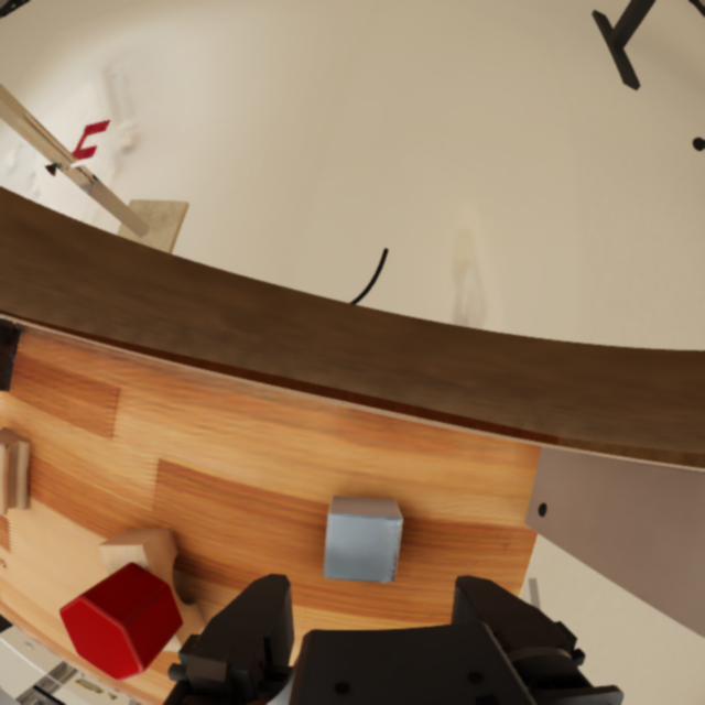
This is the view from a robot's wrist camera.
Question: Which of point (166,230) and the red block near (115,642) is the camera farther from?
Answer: Point (166,230).

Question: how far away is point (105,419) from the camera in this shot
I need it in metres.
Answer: 0.164 meters.

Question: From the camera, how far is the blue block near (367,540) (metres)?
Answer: 0.129 meters.

